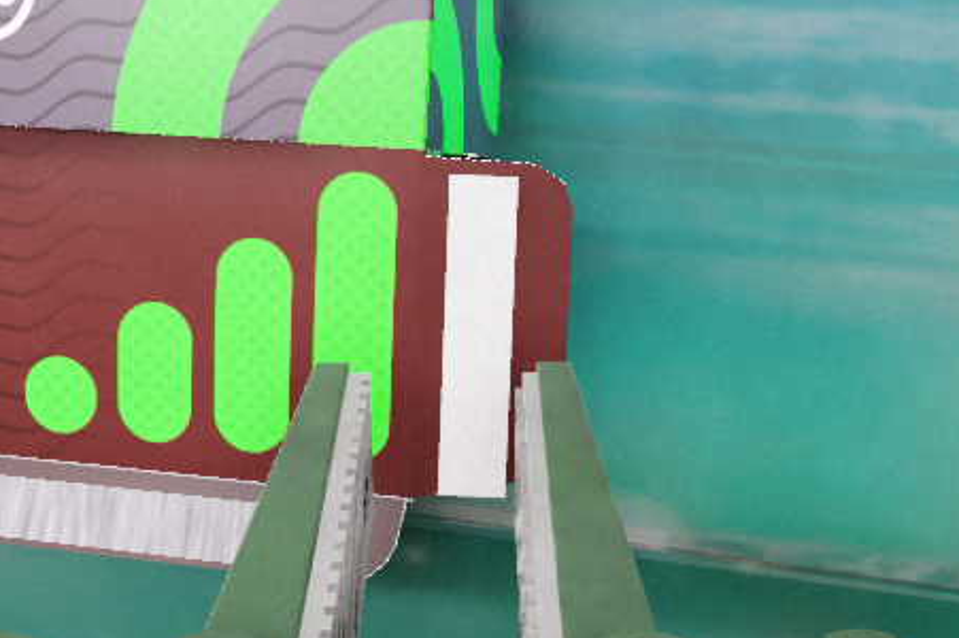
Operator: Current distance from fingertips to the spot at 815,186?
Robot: approx. 0.095m
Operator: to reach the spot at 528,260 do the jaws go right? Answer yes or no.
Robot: yes
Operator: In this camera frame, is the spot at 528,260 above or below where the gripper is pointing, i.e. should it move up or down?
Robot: up
